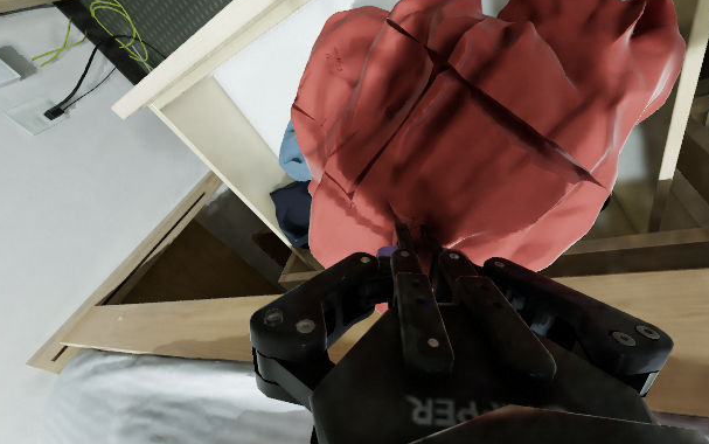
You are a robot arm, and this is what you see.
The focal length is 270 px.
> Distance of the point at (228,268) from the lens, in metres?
1.303 m
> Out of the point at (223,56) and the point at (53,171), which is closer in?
the point at (223,56)
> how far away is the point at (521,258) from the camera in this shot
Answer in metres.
0.171 m
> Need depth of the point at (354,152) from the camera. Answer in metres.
0.195 m
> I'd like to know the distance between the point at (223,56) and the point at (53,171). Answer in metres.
0.989 m
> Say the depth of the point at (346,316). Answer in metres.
0.118 m
